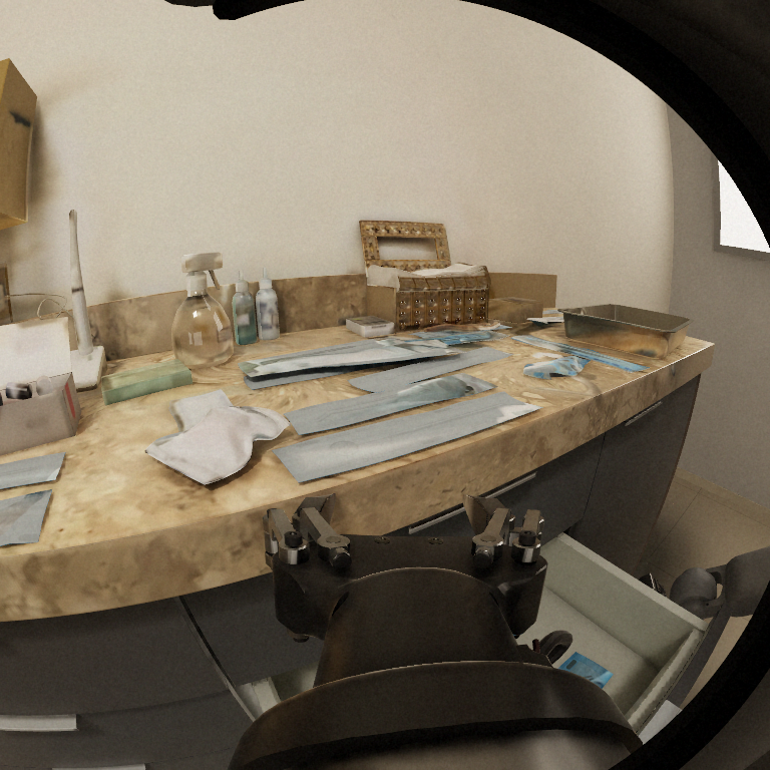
Tell me the up/down offset of the drawer at x=213, y=716 relative to the end effector's line of sight in the wrist image. (in mm)
Down by 266 mm

How far away along the pointing direction is the drawer at x=213, y=716 from the gripper fingertips? (in mm)
Approximately 24 mm

hmm, the clear spray bottle at x=212, y=347... left of my hand or right?
Left

How far forward is the clear spray bottle at x=212, y=347, measured from the fingertips along where the gripper points? (in mm)
Approximately 240 mm

nearest to the jaws — the grey pouch at x=389, y=401 or the spot at x=558, y=356?
The grey pouch at x=389, y=401

Distance of the spot at x=243, y=661 from the lens? (in mm)
Approximately 252 mm

What's the range from the camera to the spot at x=431, y=485? (in mm)
Approximately 267 mm

